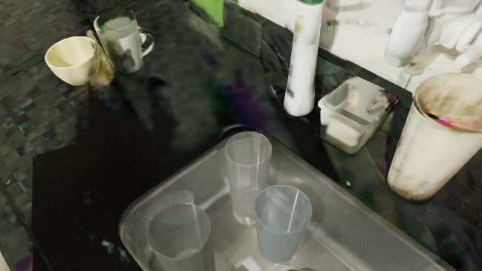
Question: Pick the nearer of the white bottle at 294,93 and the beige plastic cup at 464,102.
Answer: the beige plastic cup

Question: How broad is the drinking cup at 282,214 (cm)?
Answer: approx. 7.7 cm

